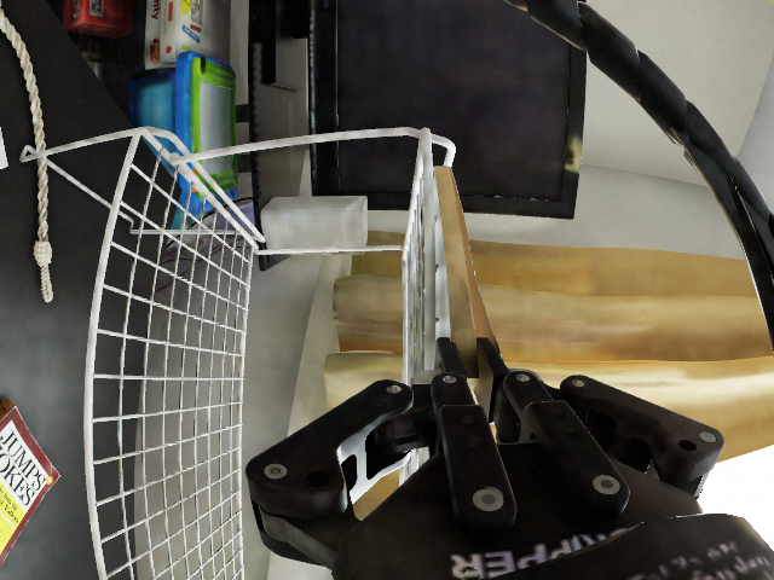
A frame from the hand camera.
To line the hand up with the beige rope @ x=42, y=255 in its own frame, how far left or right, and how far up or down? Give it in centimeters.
Left 36.9 centimetres / up 3.6 centimetres
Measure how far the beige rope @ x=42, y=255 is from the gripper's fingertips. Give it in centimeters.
About 39.0 centimetres
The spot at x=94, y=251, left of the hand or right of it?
Left
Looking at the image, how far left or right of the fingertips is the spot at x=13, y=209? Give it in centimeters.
Left 38.7 centimetres
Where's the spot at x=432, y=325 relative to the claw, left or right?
Left
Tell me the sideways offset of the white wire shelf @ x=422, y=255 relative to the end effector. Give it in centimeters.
Left 0.9 centimetres
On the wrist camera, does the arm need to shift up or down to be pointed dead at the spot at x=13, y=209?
Up
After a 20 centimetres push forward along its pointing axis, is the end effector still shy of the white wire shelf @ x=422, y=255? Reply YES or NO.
NO
